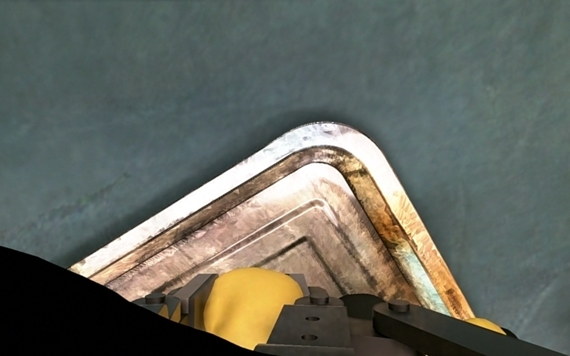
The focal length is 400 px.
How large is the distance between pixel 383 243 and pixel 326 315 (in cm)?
16.1

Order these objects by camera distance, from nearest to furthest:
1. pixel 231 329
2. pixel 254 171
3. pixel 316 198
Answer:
pixel 231 329 < pixel 254 171 < pixel 316 198

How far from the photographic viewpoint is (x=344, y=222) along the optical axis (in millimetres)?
219

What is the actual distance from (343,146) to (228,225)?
0.077m

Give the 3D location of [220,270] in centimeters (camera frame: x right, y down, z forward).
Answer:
(-3.7, 5.3, 22.5)

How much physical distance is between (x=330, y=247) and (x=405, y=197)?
2.02 inches

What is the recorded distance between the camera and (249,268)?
109 mm

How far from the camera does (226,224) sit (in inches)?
8.56

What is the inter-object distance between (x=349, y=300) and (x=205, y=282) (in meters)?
0.064

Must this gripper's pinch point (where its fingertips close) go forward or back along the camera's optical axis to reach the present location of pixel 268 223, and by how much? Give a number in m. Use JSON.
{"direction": "forward", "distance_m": 0.084}

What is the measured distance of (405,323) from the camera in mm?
81

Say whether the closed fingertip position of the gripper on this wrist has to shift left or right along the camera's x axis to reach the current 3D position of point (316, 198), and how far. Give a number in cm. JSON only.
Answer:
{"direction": "right", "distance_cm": 2.9}

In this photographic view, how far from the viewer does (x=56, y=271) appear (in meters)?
0.016

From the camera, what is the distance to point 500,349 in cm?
6.7

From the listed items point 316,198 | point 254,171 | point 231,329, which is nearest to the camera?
point 231,329

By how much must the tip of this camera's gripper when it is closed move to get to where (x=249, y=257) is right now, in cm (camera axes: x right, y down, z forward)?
(-0.8, 0.1, 8.9)

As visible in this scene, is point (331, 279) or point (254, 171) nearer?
point (254, 171)

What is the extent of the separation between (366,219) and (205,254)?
0.092 m

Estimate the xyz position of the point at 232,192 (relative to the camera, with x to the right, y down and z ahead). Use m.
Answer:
(-0.026, 0.007, 0.197)

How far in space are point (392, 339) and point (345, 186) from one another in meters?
0.131

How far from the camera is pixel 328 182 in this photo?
21.1 centimetres

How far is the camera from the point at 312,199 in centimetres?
21.4

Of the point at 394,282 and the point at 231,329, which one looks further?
the point at 394,282

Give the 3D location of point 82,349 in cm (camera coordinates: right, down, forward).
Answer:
(-0.9, 0.7, 1.7)

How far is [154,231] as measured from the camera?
20.0 centimetres

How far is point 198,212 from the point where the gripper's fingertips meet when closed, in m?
0.077

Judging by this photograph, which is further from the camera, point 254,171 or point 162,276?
point 162,276
